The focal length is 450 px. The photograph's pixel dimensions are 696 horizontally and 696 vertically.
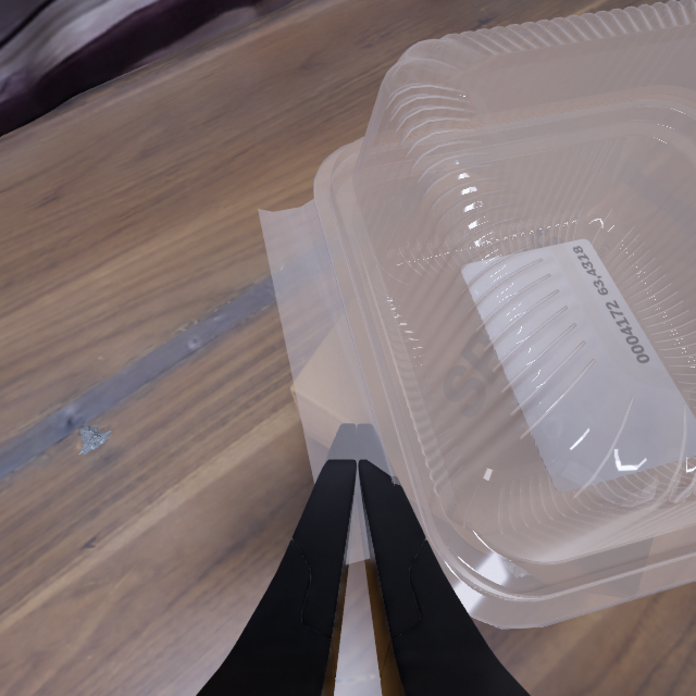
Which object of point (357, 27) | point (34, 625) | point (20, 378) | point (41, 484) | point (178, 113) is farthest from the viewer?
point (357, 27)

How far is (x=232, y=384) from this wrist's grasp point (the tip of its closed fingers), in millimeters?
176

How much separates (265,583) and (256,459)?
0.212 feet

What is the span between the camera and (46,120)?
38.3cm

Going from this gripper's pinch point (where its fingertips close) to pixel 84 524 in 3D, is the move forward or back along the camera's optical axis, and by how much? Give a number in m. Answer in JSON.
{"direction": "forward", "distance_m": 0.126}

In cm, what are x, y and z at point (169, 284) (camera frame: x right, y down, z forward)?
(-12.4, -4.4, 31.2)

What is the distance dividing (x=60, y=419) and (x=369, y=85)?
0.36 m

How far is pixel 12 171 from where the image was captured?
1.175ft

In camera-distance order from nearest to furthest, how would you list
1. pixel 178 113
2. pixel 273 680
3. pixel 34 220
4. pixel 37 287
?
pixel 273 680
pixel 37 287
pixel 34 220
pixel 178 113

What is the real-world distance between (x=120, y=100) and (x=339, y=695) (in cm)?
46.3

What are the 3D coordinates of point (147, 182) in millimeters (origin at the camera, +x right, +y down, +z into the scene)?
(-157, -130, 352)

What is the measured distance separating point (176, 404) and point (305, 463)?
0.09m

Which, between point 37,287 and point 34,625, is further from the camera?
point 37,287

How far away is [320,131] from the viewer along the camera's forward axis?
1.226ft

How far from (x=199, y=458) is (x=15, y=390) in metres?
0.13

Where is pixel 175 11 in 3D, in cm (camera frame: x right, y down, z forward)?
(-15.4, -30.0, 40.1)

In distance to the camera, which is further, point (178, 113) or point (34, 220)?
point (178, 113)

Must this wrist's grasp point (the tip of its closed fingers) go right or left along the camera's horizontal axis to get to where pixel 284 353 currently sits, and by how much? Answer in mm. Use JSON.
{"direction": "left", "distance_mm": 43}

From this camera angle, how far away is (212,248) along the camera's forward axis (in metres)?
0.32

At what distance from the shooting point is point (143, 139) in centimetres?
37.1

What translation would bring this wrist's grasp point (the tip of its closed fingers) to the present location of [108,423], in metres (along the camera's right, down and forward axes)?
(-0.146, 0.022, 0.150)

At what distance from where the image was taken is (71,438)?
0.27 meters

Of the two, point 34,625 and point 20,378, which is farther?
point 20,378

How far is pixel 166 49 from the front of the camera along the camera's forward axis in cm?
42.0

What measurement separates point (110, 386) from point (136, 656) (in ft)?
0.48

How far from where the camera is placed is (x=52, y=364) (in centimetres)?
28.7

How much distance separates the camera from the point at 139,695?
21.4cm
